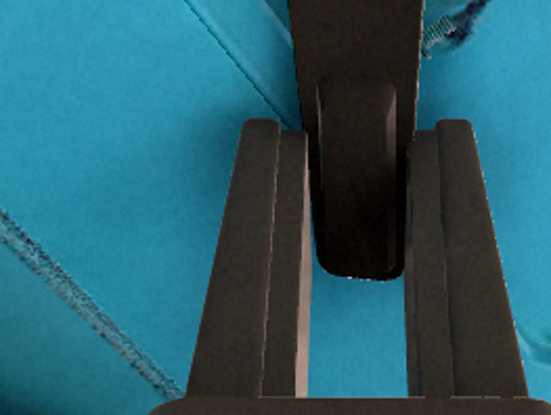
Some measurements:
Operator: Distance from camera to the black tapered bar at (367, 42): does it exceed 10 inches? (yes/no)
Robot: No.
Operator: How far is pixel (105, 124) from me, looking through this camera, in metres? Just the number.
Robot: 0.154
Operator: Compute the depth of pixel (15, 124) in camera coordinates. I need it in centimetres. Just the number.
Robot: 15.4
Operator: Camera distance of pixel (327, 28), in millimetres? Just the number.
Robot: 135
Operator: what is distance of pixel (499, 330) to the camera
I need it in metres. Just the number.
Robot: 0.121
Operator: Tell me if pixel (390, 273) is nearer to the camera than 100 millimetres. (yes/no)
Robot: No.
